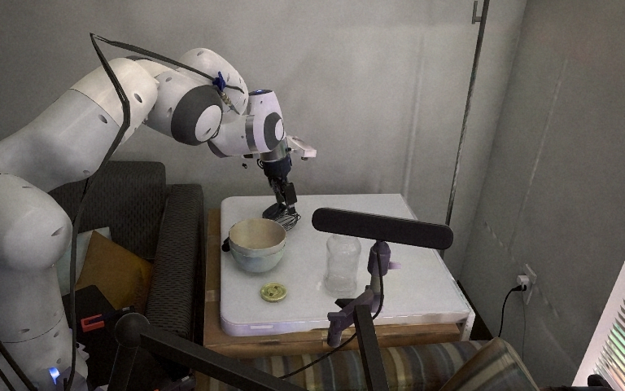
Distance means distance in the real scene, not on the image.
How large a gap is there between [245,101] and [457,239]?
55.27 inches

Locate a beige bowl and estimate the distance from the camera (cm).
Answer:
(255,232), 144.7 cm

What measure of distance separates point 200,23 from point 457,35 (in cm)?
84.4

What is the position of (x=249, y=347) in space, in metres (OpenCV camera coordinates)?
(-0.145, 0.349, 1.226)

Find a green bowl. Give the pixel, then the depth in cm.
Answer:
(269, 261), 134.1 cm

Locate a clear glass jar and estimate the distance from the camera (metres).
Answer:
(337, 283), 1.302 metres

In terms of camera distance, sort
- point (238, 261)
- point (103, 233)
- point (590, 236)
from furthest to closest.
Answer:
point (103, 233), point (590, 236), point (238, 261)

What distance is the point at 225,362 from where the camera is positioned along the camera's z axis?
0.605m

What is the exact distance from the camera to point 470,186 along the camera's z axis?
209.1 cm

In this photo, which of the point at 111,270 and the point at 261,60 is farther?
the point at 261,60

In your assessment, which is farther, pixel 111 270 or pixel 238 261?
pixel 111 270

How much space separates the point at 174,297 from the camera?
4.479ft

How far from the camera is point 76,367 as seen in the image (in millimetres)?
887

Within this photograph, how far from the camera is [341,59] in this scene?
1772 mm

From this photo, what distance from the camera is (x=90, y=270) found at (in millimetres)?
1511

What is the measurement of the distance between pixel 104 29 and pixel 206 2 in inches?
12.62

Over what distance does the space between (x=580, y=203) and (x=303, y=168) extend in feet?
2.996

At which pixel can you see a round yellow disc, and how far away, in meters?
(274, 292), 1.306 meters

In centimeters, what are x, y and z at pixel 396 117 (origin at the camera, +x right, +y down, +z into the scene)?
(30.0, -27.7, 190.3)

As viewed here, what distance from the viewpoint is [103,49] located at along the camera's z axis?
65.12 inches

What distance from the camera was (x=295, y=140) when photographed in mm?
1482
